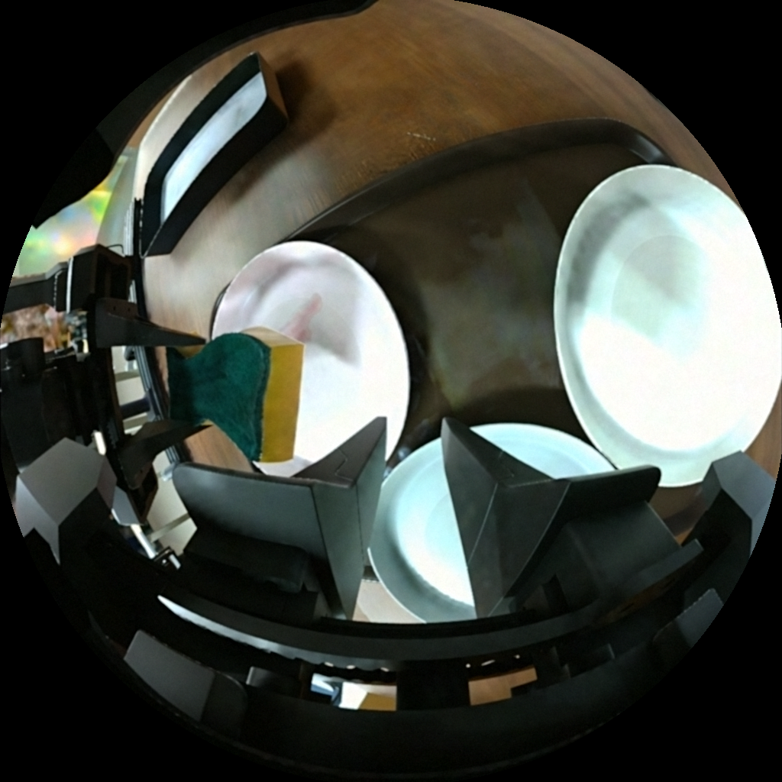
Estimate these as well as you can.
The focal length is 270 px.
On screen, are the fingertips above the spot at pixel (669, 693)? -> yes
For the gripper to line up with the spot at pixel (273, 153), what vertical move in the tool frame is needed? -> up by 19.9 cm
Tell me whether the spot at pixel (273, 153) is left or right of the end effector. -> left
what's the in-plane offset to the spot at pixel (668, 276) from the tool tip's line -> right by 14.9 cm, up by 8.3 cm
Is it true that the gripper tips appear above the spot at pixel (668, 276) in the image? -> no
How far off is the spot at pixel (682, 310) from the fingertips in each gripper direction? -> right by 15.9 cm, up by 6.6 cm, forward by 0.8 cm
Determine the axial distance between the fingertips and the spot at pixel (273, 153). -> ~14.5 cm
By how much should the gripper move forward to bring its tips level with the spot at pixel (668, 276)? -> ~1.5 cm
